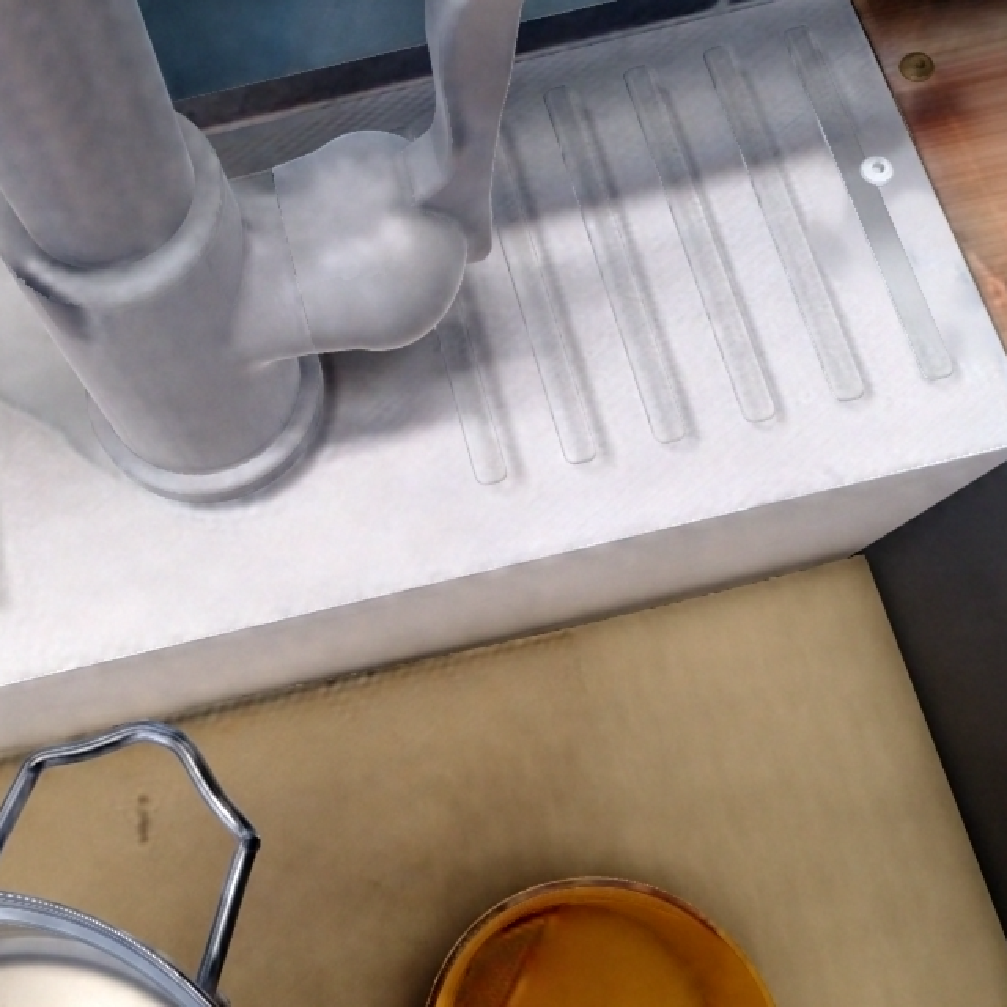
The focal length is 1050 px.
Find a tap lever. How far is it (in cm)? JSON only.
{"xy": [403, 255], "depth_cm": 16.5}
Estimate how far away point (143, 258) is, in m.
0.15
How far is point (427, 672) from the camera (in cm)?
29.7
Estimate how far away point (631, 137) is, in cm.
23.1
